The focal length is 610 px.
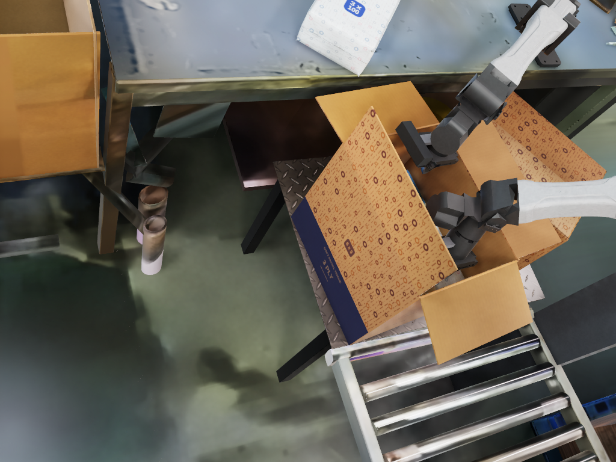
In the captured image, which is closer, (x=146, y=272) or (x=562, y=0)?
(x=562, y=0)

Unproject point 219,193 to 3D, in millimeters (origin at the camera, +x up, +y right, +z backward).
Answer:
(122, -285, -1965)

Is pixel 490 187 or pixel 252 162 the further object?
pixel 252 162

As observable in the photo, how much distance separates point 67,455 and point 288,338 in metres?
0.668

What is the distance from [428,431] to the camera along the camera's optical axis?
1.841 metres

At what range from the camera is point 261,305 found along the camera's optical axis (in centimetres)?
184.0

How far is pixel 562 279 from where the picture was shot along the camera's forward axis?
2295 mm

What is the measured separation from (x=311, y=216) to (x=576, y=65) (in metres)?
0.818

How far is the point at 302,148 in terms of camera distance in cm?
174.5

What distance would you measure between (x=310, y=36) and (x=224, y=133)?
2.879 feet

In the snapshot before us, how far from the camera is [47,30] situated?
55.80 inches

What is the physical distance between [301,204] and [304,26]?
1.262ft

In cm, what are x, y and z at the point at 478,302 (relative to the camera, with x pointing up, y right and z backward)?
(-13.5, 32.3, -114.9)

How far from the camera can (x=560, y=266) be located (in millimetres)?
2320

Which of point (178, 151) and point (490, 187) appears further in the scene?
point (178, 151)

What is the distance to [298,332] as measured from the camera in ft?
6.041

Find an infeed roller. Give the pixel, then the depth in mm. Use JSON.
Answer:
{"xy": [521, 381], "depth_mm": 1467}

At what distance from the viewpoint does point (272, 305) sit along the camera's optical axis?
6.077 feet
